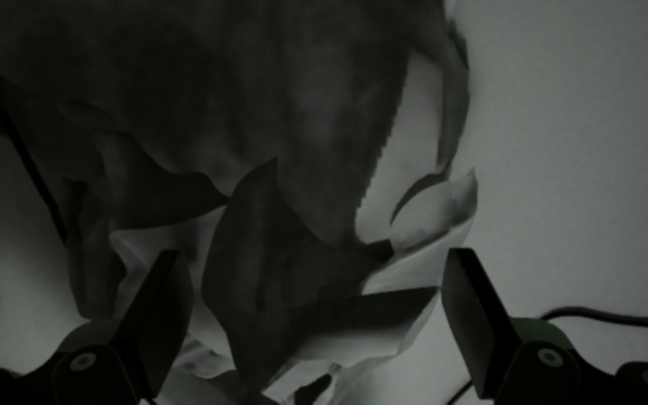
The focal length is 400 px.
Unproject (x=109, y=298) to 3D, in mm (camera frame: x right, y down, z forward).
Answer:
(-86, 38, 160)

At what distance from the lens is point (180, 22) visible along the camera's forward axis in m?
0.097

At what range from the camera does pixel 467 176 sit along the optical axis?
0.164m

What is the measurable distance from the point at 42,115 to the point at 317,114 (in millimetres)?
127

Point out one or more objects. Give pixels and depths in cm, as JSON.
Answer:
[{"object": "black cable", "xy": [60, 223], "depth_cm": 18.2}]

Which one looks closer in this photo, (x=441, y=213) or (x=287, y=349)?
(x=287, y=349)

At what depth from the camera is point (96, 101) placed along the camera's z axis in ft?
0.371

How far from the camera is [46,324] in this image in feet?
0.894

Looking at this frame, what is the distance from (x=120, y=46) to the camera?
99 mm

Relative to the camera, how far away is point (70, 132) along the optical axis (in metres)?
0.175

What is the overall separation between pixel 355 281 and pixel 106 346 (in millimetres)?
93

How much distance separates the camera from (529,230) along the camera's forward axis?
0.787 ft

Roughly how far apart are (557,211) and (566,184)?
0.060ft

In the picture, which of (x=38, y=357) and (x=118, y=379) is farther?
(x=38, y=357)

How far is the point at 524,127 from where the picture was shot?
0.681ft

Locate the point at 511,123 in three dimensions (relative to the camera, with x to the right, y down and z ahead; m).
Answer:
(0.097, -0.041, 0.206)

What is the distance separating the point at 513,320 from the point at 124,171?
136mm
